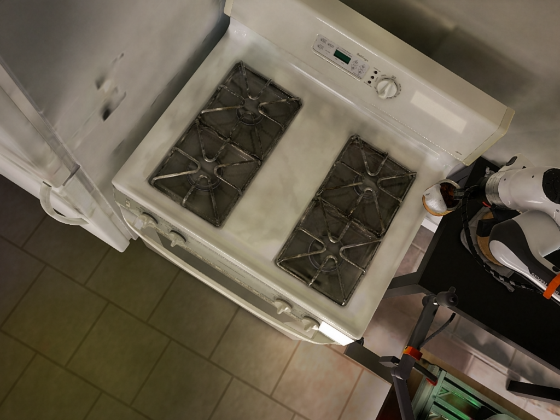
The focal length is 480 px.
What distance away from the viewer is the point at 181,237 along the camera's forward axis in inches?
50.42

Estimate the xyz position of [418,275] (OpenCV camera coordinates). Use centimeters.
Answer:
(44.4, 20.9, 153.9)

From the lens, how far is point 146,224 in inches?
50.54

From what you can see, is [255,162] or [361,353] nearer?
[255,162]

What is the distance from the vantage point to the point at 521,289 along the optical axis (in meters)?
1.527

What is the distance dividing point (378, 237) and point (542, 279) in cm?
46.8

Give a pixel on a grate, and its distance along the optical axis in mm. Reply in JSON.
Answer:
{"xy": [243, 65], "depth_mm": 1342}

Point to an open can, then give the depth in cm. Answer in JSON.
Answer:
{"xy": [440, 208], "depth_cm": 123.0}

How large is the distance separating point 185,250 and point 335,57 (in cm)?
69.8

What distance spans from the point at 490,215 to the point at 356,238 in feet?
1.694

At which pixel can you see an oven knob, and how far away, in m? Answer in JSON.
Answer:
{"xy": [389, 88], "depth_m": 1.169}

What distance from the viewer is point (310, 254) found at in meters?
1.243

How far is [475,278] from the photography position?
151.1cm

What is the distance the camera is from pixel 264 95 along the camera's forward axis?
1393 millimetres

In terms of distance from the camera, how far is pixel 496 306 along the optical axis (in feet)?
4.922

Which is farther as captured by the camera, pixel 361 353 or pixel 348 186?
pixel 361 353

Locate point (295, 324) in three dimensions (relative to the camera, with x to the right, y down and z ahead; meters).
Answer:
(0.048, 0.362, 1.525)

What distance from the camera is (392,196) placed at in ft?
4.329

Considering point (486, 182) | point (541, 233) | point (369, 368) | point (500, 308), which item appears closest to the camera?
point (541, 233)

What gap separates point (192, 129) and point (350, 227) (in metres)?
0.514
